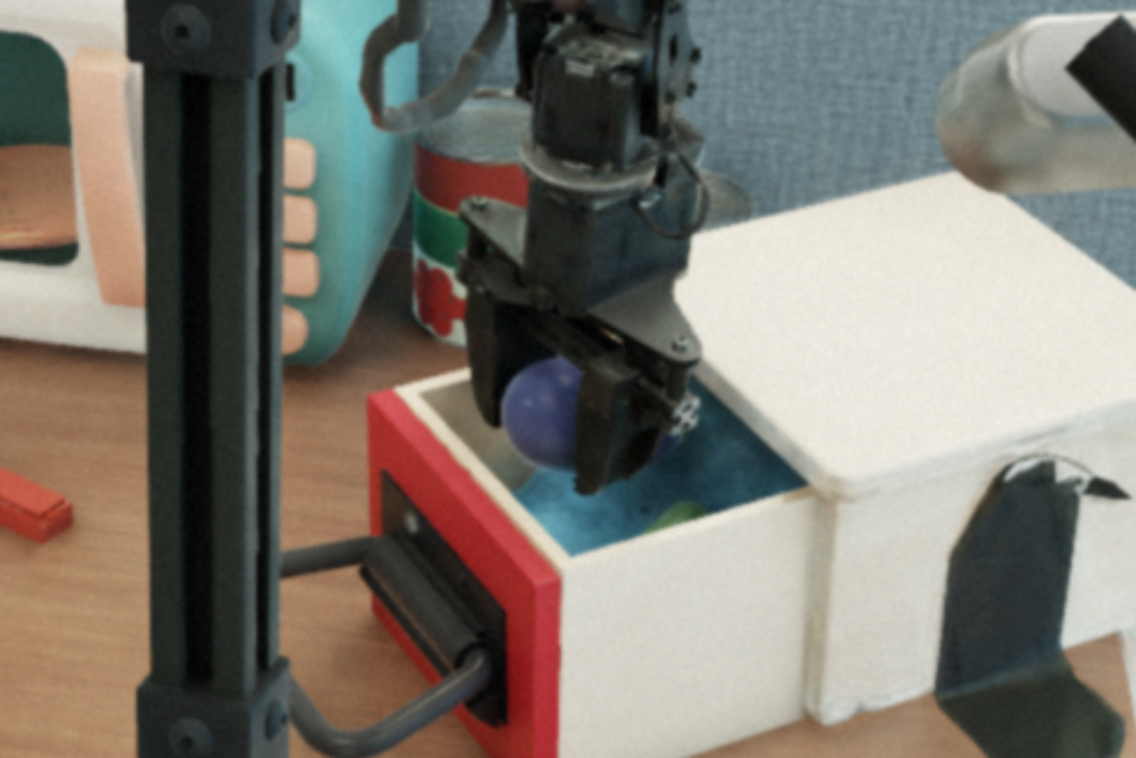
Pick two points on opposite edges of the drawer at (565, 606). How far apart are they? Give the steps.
True size: about 15.9 cm
Edge pixels: (319, 543), (807, 668)
Apparent size = sqrt((807 - 319)^2 + (668 - 543)^2) = 504 px
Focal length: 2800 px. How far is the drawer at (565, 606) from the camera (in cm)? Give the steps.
Distance from the camera = focal length * true size / apparent size = 2800 * 15.9 / 504 = 88.3 cm
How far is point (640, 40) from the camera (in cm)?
78.9
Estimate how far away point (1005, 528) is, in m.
0.878
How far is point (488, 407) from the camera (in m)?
0.872
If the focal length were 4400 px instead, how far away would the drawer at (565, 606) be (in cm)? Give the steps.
Distance from the camera = focal length * true size / apparent size = 4400 * 15.9 / 504 = 138.8 cm
